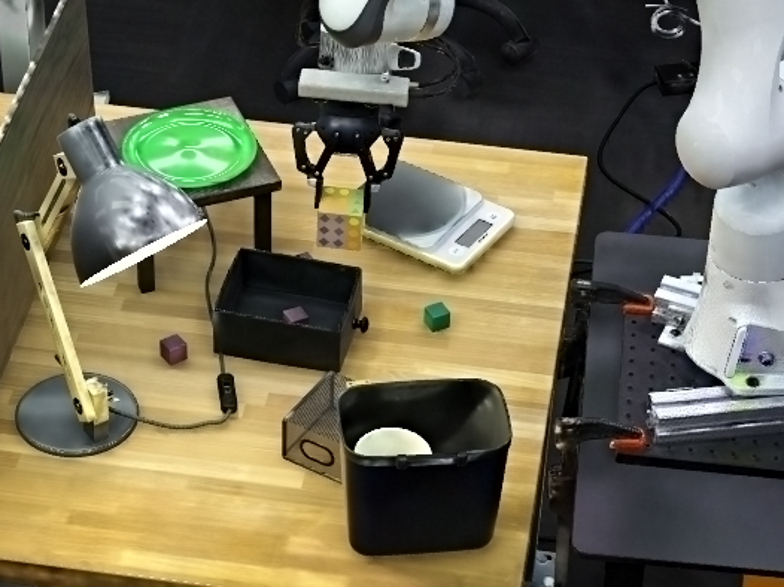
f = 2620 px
between the black open box and the desk lamp near (x=100, y=245) which is further from camera -> the black open box
In the real world, how wide is the large wooden puzzle cube near (x=339, y=206)? -> roughly 0.2 feet
Need depth of the black trash bin near (x=437, y=513) from the camera. -> roughly 9.7 feet
